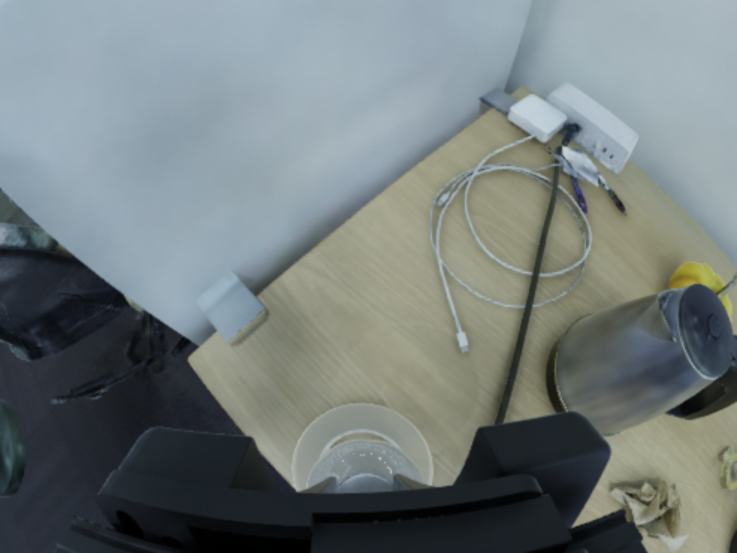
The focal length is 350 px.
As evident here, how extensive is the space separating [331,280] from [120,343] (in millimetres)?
1183

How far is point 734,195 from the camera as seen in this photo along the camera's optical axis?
419mm

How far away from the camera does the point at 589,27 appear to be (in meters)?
0.46

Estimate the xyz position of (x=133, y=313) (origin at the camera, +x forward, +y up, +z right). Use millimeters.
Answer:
(1168, -146, -914)

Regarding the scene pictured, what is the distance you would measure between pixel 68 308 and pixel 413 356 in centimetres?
50.9

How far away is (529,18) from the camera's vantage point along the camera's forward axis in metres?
0.54

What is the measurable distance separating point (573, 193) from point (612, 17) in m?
0.37

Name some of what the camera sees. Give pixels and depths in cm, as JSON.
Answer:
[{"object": "black power cable", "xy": [509, 386], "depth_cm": 33.6}, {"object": "white power box", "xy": [604, 132], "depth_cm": 46.1}, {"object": "white charger cable", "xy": [462, 341], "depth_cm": 36.6}, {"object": "white charger brick", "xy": [550, 123], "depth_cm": 48.8}]

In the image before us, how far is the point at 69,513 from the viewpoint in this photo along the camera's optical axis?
2.608 ft

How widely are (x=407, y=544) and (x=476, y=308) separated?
378mm

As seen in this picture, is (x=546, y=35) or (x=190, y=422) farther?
(x=190, y=422)

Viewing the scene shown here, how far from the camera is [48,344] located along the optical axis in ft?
1.32

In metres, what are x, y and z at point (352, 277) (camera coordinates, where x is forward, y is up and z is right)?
(0.404, -0.001, -0.019)

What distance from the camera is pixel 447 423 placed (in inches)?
13.17

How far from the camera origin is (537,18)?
526 mm

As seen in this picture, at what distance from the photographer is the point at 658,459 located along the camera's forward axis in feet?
0.98

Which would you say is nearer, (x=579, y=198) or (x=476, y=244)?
(x=476, y=244)
